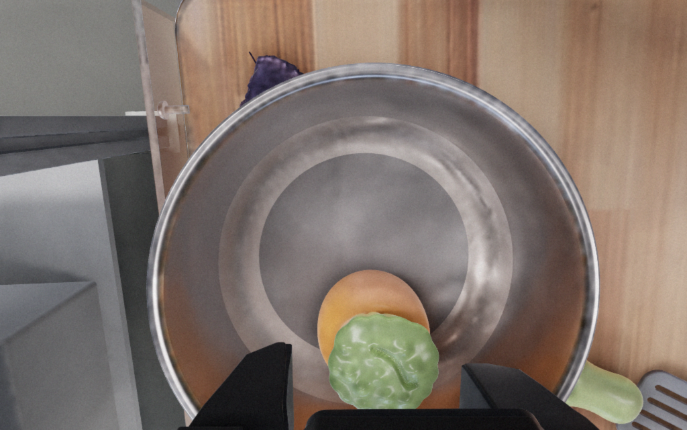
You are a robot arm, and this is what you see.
What's the sideways correction so the jaws line up with the spatula (mm)? Return JSON. Use signs: + is right.
Answer: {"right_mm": 97}
Quick one: fingertip distance to pixel (271, 240) (mm)? Return JSON.
Answer: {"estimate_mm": 68}
Along the line the hand is pointing, how far ahead of the fingertips does the toy lie (mm)? Return JSON.
Answer: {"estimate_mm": 6}
